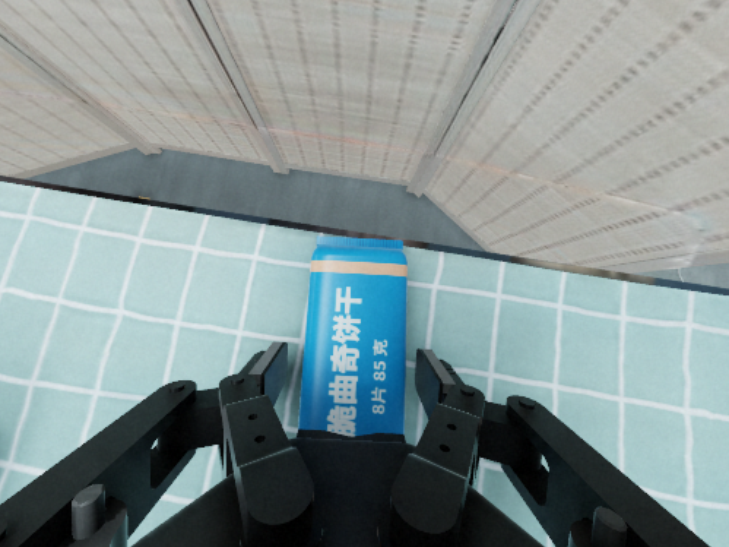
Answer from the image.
(1) Should the gripper go up or down in the onboard camera view so it's aimed squarely at point (x=177, y=208)? Tell me briefly.
Solution: Up, in the image.
(2) Am I closer to point (x=43, y=446) or to point (x=133, y=338)? Answer in a sentence.
Solution: That would be point (x=133, y=338).
(3) How far must the arm move sideways so the gripper is aligned with point (x=177, y=208)? No need to be exact. Tell me briefly.
Solution: Maybe 12 cm to the left.
(4) Work out how far point (x=177, y=208) is from the camera's viewpoint. No need to be exact. Tell me briefly.
Solution: Looks like 19 cm.
